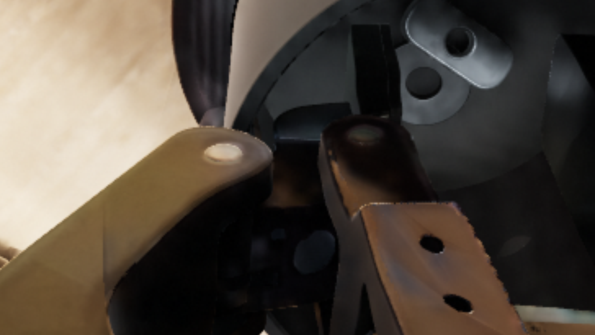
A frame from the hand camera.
Given the gripper's current pointing direction, how far ahead of the fingertips is the slide nut, in centimeters? Number only. Answer: 2.2
what sideways move puts the gripper in line with the slide nut, in centimeters? Number only. Use signs: + is right. Answer: 0.6
